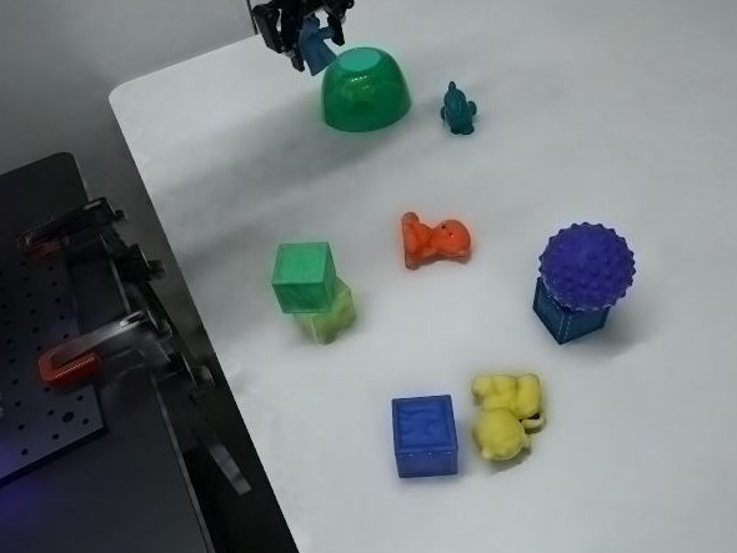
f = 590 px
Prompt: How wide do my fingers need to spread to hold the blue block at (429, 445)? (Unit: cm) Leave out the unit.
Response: 5.4

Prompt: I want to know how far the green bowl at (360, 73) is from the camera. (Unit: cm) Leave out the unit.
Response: 88.0

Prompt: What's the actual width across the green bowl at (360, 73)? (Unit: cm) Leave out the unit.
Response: 13.6

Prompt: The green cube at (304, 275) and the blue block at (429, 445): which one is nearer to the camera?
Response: blue block

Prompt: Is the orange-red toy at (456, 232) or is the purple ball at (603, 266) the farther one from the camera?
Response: orange-red toy

